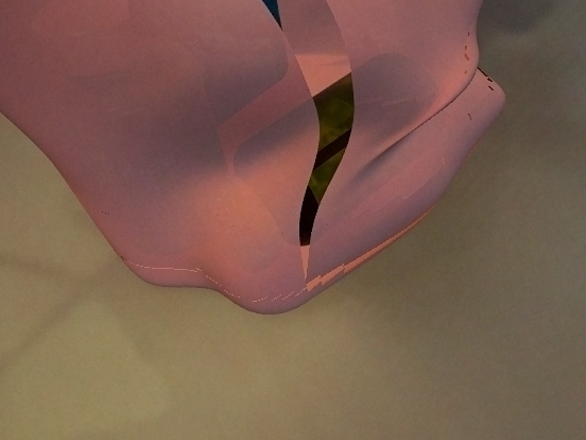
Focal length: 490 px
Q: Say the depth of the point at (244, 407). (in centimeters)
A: 16.4
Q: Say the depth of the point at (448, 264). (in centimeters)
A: 19.2
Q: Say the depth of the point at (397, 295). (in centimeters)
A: 18.5
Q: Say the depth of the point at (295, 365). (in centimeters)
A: 17.2
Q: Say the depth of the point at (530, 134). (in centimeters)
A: 23.6
